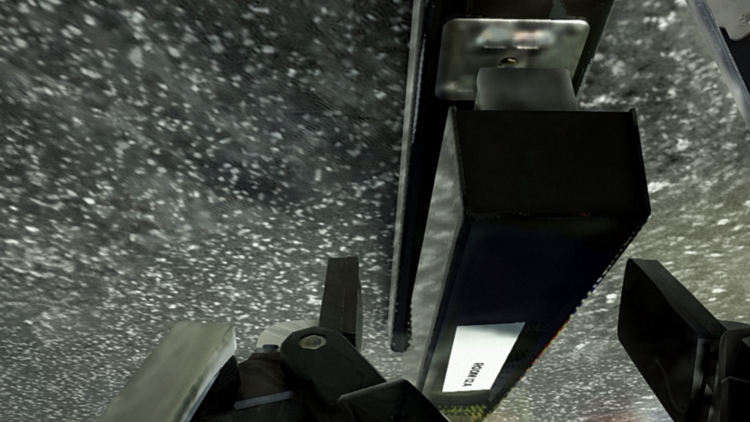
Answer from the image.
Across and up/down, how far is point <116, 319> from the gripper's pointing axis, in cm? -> Left: 12.2 cm; down: 4.8 cm
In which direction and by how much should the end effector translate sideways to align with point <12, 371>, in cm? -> Left: 18.2 cm
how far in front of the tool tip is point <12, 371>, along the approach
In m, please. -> About 0.104 m
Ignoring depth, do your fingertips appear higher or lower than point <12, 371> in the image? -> Higher
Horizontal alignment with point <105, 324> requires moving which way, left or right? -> Left
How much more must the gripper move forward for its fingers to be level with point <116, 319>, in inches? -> About 2.9 in
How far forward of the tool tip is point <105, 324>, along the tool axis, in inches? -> About 3.0 in
